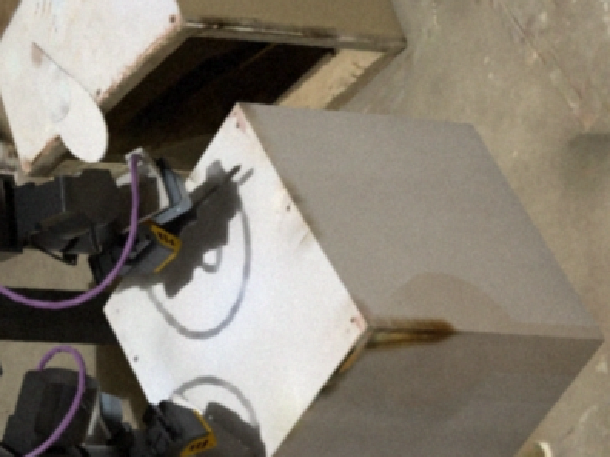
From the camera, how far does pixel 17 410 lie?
3.733 metres

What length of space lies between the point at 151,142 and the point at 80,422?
27.24 inches

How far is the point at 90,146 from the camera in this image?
414.5cm

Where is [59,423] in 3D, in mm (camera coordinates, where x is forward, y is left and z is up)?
(3724, 233, -186)

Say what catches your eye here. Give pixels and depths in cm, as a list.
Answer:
- white teardrop-shaped cutout (73, 105): 417.3 cm

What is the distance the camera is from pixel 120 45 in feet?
13.512

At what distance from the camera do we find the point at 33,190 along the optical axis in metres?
3.805

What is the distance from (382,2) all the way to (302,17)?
5.21 inches

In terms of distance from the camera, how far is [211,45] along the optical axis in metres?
4.473

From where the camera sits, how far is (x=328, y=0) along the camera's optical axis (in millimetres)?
4196

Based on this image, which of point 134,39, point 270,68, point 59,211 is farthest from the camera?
point 270,68

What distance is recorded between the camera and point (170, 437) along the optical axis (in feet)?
12.405

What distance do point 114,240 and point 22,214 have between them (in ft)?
0.406

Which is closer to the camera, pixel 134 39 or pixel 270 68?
pixel 134 39

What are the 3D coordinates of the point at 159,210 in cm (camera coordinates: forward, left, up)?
(386.3, 14.4, 1.8)

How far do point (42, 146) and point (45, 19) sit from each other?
13.8 cm

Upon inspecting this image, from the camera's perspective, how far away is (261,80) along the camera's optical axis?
14.439 feet

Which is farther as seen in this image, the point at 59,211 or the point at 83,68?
the point at 83,68
